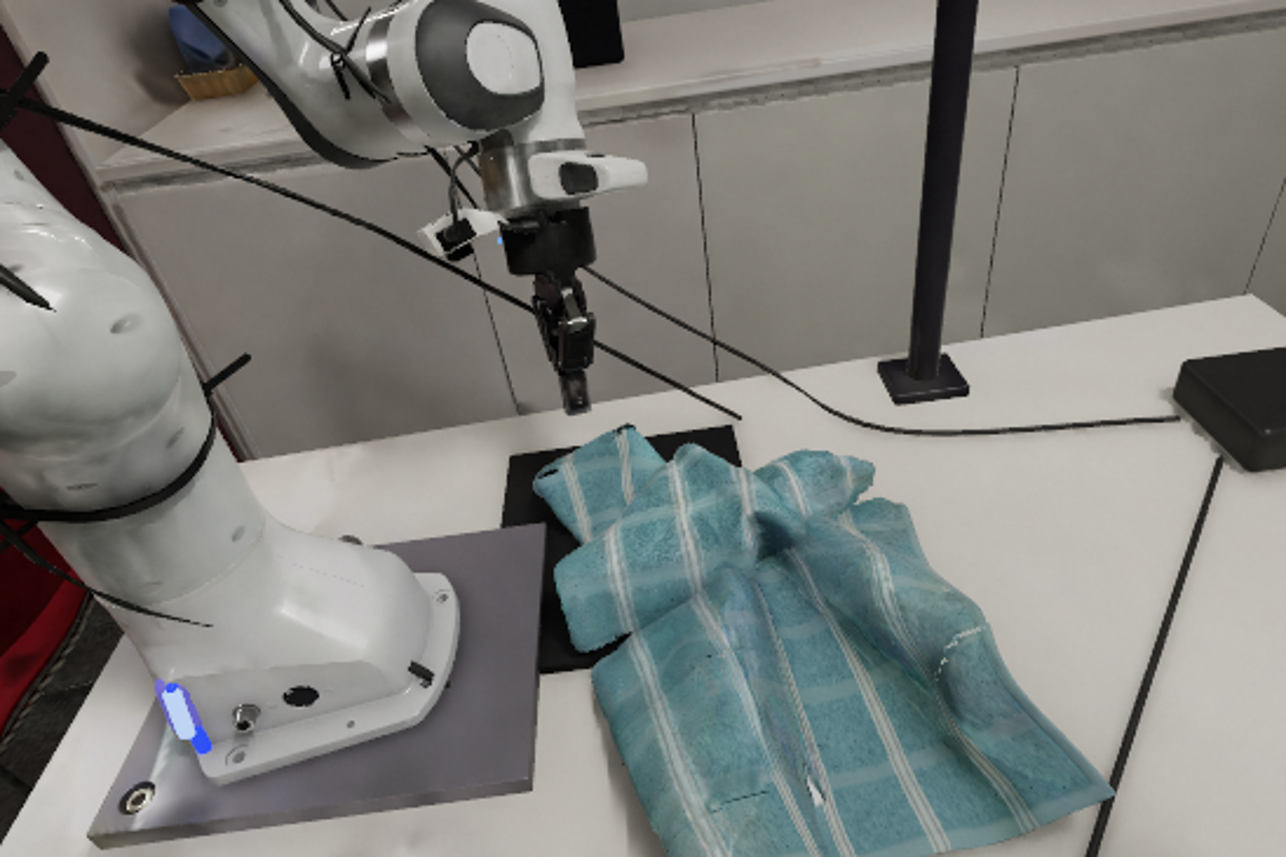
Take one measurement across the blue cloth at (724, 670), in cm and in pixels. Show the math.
Physical size ≈ 25.0 cm
Opposite edges: (607, 720), (942, 579)
Size in the image = √((942 − 607)² + (720 − 579)²) = 363 px
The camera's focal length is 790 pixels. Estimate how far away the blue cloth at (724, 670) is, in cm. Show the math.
Distance from the camera = focal length × physical size ÷ size in the image = 790 × 25.0 ÷ 363 = 54.4 cm
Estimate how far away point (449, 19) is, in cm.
50.4
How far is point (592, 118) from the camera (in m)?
1.43
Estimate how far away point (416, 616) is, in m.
0.61
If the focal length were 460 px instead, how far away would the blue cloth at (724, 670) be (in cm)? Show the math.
Distance from the camera = focal length × physical size ÷ size in the image = 460 × 25.0 ÷ 363 = 31.7 cm
